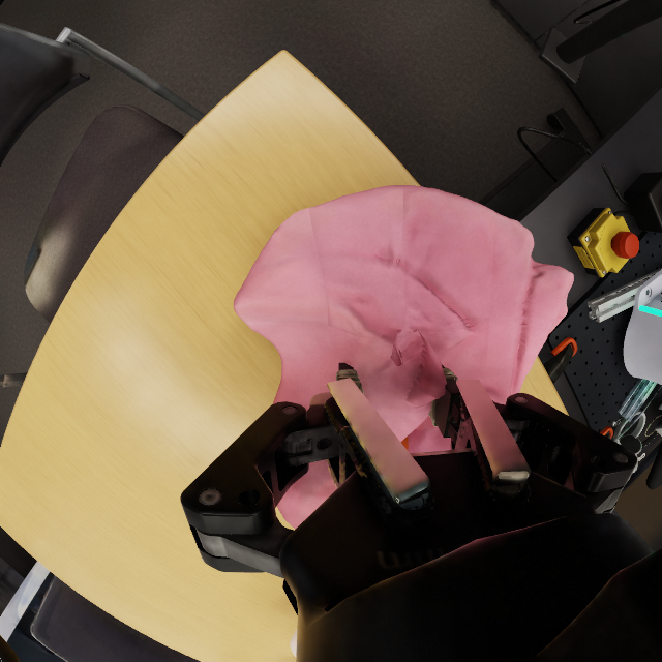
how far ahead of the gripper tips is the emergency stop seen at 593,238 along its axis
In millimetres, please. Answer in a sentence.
In the pointing direction, the distance still to close between the jaws and the emergency stop seen at 593,238 is 192 mm.

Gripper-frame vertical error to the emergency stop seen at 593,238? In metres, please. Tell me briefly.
Move the gripper 0.088 m up.

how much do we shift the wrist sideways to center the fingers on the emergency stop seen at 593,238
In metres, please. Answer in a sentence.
To be in line with the emergency stop seen at 593,238, the fingertips should slide 0.304 m to the right.

